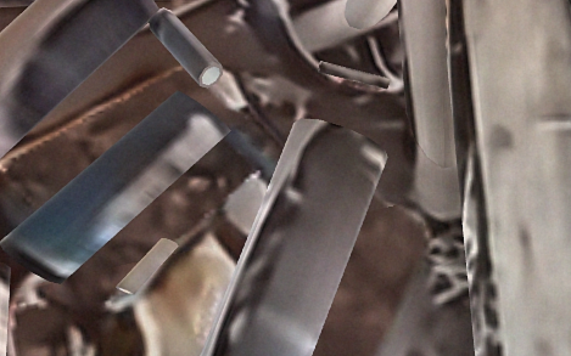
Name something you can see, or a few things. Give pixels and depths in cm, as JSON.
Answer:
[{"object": "long beige pipe", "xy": [527, 292], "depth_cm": 22.4}]

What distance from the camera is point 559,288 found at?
22.2 centimetres

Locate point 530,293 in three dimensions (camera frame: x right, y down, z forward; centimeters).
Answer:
(8.2, 3.9, 22.4)

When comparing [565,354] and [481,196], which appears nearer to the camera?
[565,354]

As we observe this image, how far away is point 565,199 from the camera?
8.98 inches

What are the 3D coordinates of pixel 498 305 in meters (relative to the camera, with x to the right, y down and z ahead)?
(0.074, 0.045, 0.230)

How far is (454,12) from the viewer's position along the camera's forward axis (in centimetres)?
25.6

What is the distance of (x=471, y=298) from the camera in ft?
0.805

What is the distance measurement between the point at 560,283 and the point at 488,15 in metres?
0.099

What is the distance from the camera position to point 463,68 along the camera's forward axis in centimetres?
25.0

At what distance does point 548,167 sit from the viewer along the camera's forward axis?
23.0cm

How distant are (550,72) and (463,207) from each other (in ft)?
0.186

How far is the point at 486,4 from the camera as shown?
0.245m

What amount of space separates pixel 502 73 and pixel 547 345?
9.6 centimetres

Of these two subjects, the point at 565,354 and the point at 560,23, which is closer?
the point at 565,354

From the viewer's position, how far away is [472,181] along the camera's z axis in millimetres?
243

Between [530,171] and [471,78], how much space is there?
4.1 centimetres
